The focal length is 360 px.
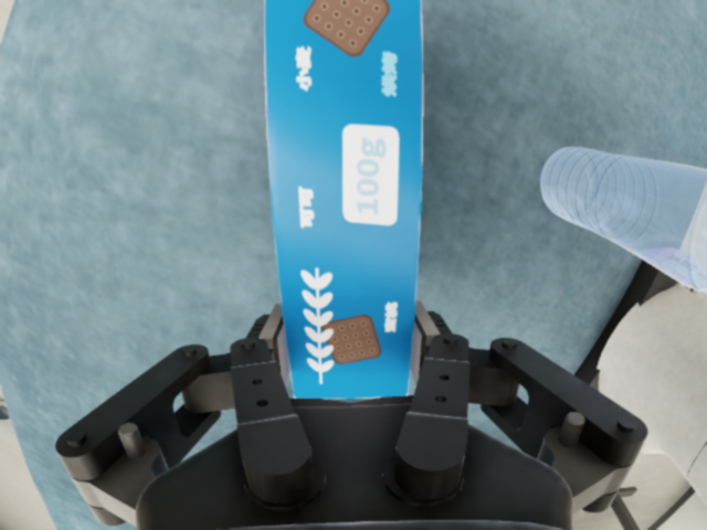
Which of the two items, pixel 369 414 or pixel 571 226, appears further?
pixel 571 226

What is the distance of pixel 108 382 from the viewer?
1.008 ft

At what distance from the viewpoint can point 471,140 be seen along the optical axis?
0.775 ft

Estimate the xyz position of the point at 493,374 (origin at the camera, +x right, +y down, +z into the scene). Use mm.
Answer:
(43, 34, 102)

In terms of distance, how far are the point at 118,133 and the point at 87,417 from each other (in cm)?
24.0

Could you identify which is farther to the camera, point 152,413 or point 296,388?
point 296,388

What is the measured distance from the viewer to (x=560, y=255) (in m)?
0.27

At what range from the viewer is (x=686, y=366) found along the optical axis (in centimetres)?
19.5

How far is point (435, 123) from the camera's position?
0.761 feet

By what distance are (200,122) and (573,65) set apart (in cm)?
28.2

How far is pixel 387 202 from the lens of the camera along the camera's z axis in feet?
0.37

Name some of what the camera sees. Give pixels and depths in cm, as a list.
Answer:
- blue box [354, 254]: 12.0 cm
- clear water bottle [588, 188]: 18.3 cm

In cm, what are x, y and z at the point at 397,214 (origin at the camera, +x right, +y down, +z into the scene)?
(1.4, -1.6, 11.5)

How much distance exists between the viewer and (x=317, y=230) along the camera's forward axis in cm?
11.6

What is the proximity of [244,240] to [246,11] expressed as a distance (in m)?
0.17

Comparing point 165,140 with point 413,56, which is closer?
point 413,56

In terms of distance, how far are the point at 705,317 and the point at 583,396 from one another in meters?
0.28

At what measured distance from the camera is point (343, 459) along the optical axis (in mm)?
63
